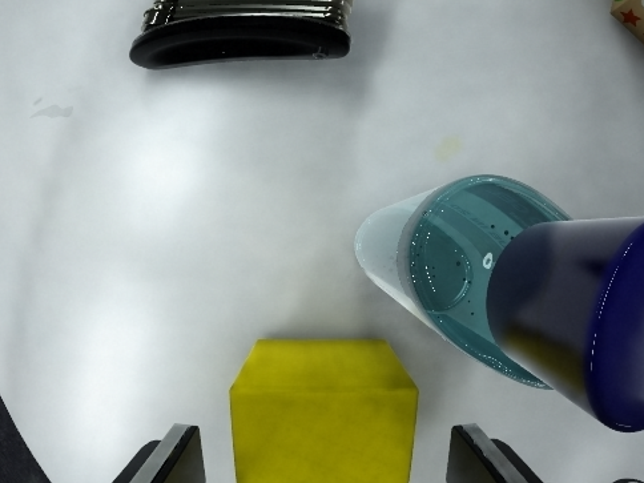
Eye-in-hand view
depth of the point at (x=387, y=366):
4.4 inches.
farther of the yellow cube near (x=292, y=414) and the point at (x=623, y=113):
The point at (x=623, y=113).
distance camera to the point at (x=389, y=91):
5.6 inches.
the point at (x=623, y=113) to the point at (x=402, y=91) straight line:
4.6 inches.
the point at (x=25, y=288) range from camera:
5.6 inches.
